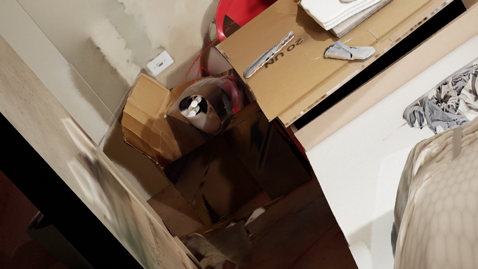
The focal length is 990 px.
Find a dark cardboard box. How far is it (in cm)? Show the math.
Pixel: (262, 143)
Edges: (237, 111), (295, 188)
Size in pixels = √((295 − 237)² + (188 − 111)²) = 96 px
True size ≈ 42.8 cm
Distance from the camera = focal length × true size ÷ size in pixels = 990 × 42.8 ÷ 96 = 441.4 cm
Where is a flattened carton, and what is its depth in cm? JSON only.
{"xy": [421, 16], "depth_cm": 295.5}
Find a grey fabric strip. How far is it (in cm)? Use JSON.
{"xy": [341, 53], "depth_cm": 302.0}
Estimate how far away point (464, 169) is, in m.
2.345
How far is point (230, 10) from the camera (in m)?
4.371
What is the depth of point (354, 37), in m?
3.081
